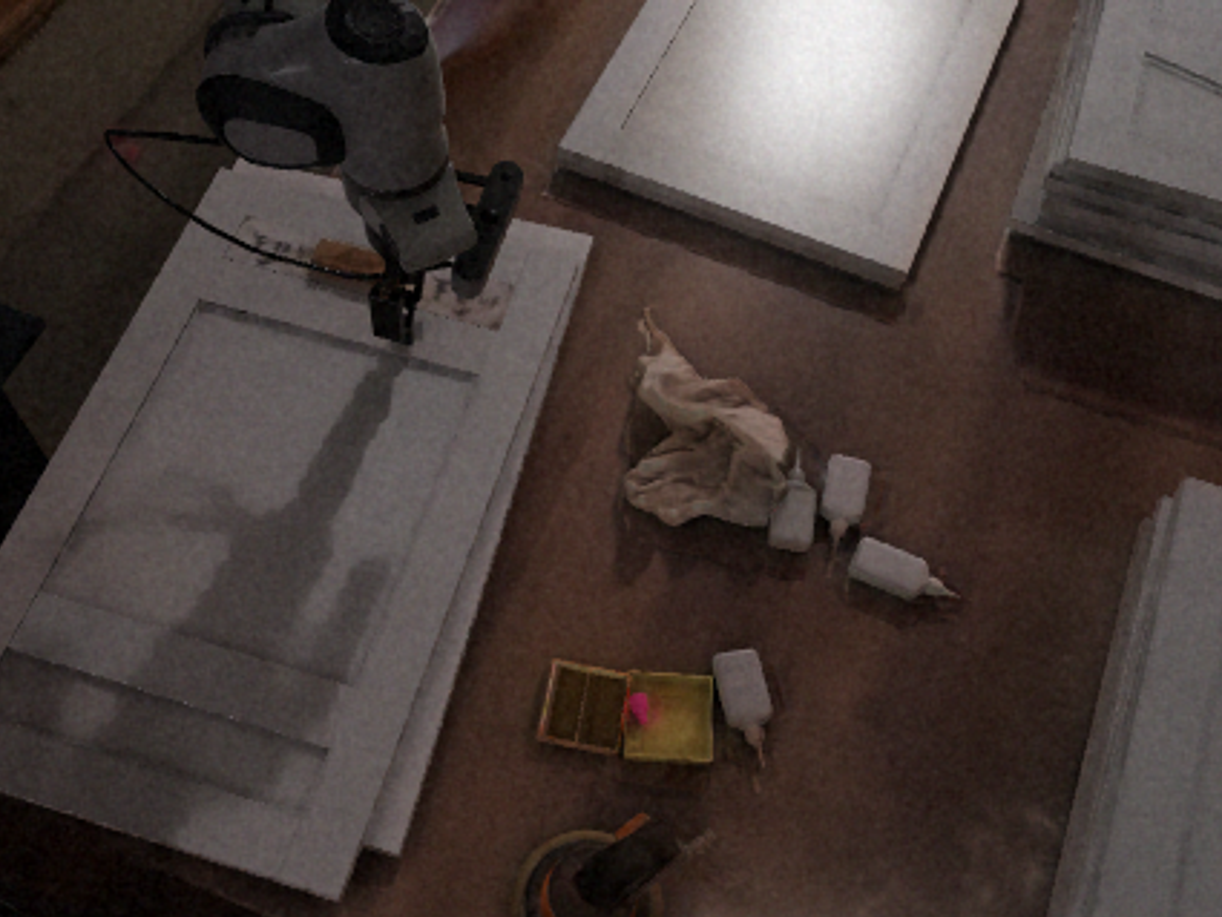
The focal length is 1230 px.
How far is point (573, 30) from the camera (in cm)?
143.3
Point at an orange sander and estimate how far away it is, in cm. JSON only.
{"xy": [599, 906], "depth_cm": 89.2}
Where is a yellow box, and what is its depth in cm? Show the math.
Pixel: (582, 711)
Opposite edges: (543, 703), (712, 722)
Span in the image = sqrt((712 - 543)^2 + (722 - 703)^2) = 170 px
True span: about 14.5 cm
Distance from the camera = focal length * true span / span in the image = 1230 * 14.5 / 170 = 104.9 cm
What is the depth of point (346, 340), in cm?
118.8
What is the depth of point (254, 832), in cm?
96.3
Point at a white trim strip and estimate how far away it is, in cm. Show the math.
Pixel: (173, 656)
Opposite edges: (23, 620), (342, 718)
Span in the image = sqrt((342 - 23)^2 + (718 - 620)^2) = 334 px
True span: about 28.6 cm
Distance from the camera = focal length * true span / span in the image = 1230 * 28.6 / 334 = 105.3 cm
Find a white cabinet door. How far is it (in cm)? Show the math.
Pixel: (309, 495)
Opposite edges: (60, 443), (456, 592)
Span in the image = sqrt((456 - 60)^2 + (592 - 443)^2) = 423 px
True span: about 39.1 cm
Distance from the camera = focal length * true span / span in the image = 1230 * 39.1 / 423 = 113.7 cm
